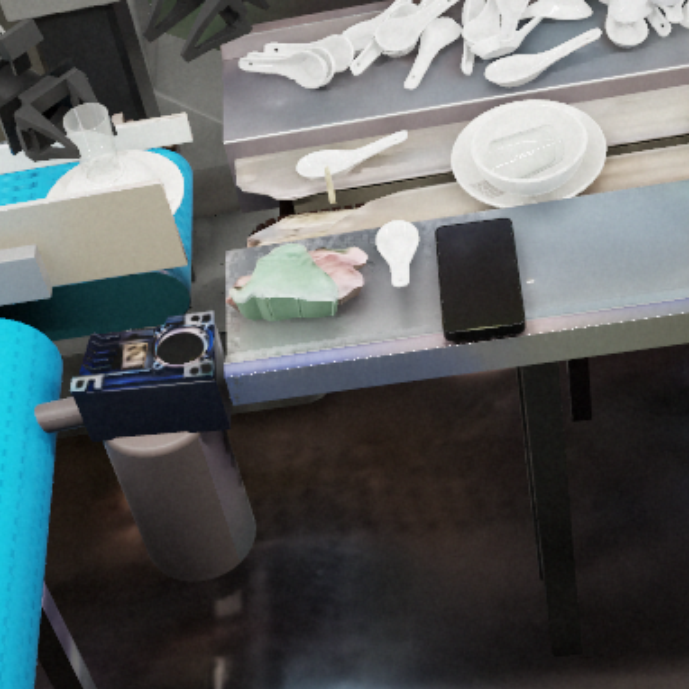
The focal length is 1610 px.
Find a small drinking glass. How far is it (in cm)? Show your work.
Position in the image: (85, 125)
Opposite edges: (81, 104), (103, 172)
Size in pixels = sqrt((103 - 81)^2 + (172 - 104)^2) = 71 px
Actual size: about 7.4 cm
Distance = focal length * actual size / size in pixels = 1610 * 7.4 / 71 = 167.8 cm
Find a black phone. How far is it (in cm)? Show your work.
Position in the image: (478, 311)
Opposite edges: (438, 284), (519, 274)
Size in pixels = sqrt((519 - 438)^2 + (284 - 274)^2) = 82 px
Actual size: about 7.7 cm
Distance = focal length * actual size / size in pixels = 1610 * 7.7 / 82 = 151.2 cm
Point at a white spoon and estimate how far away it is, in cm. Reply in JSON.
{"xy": [439, 35], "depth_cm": 180.4}
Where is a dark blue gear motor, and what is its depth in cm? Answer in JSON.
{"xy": [143, 399], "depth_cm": 156.0}
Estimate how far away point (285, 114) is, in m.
1.805
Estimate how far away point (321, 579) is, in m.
2.410
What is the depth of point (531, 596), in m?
2.308
